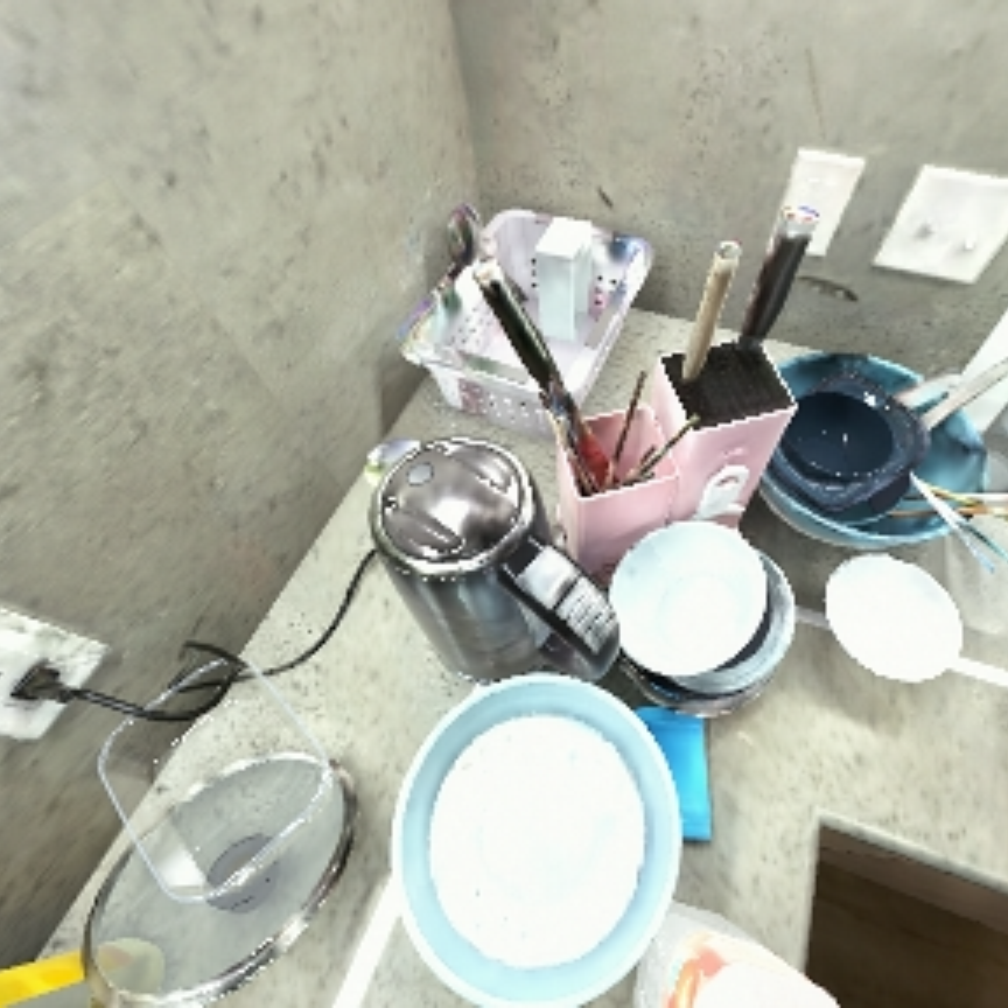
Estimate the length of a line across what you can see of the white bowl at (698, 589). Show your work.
Physical size ≈ 14.4 cm
Opposite edges: (687, 522), (687, 675)
Size in pixels = 675 - 522 = 153 px
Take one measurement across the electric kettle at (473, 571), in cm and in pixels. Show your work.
Physical size ≈ 12.5 cm
Opposite edges: (410, 610), (549, 525)
Size in pixels = √((549 - 410)² + (610 - 525)²) = 163 px
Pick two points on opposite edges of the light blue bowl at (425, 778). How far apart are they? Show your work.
Physical size ≈ 21.8 cm
Opposite edges: (392, 841), (682, 841)
Size in pixels = 682 - 392 = 290 px
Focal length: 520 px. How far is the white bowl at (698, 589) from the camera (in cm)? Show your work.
Depth = focal length × physical size / size in pixels = 520 × 14.4 / 153 = 48.9 cm
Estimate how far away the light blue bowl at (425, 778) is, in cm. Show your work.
Depth = focal length × physical size / size in pixels = 520 × 21.8 / 290 = 39.1 cm
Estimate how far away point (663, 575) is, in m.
0.541
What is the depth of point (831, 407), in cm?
57.0
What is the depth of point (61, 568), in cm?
36.4
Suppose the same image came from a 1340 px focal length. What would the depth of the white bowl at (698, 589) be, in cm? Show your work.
Depth = focal length × physical size / size in pixels = 1340 × 14.4 / 153 = 126.1 cm
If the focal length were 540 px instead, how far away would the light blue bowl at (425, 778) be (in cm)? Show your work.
Depth = focal length × physical size / size in pixels = 540 × 21.8 / 290 = 40.6 cm
